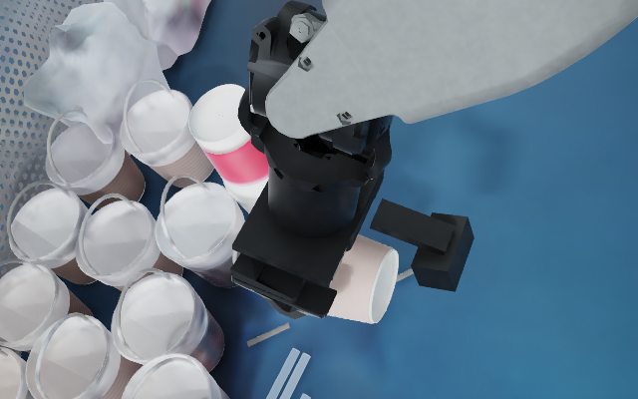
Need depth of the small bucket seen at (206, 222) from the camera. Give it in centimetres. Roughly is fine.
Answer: 68
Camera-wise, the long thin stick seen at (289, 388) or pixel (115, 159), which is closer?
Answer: long thin stick seen at (289, 388)
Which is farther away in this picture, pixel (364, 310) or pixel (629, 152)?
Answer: pixel (629, 152)
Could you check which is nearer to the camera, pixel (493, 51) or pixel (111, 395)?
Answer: pixel (493, 51)
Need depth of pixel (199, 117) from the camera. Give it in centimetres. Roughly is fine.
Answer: 58
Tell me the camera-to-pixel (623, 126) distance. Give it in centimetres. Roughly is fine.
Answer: 63
